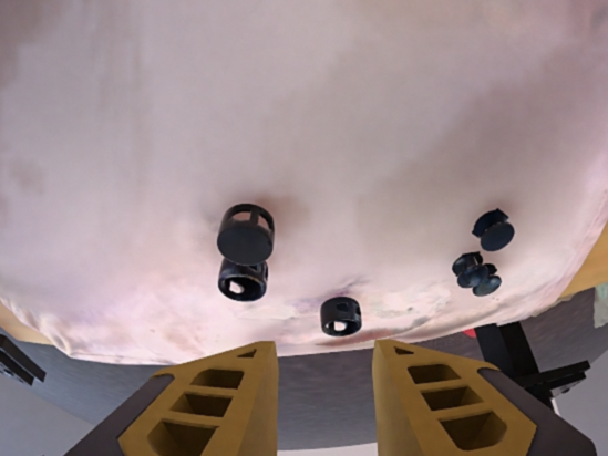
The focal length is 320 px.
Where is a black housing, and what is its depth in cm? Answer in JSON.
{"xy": [248, 248], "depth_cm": 8.6}
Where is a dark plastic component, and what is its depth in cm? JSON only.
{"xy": [496, 238], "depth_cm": 9.5}
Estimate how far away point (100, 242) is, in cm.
9.7
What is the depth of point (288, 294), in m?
0.119
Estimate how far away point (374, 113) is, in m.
0.073
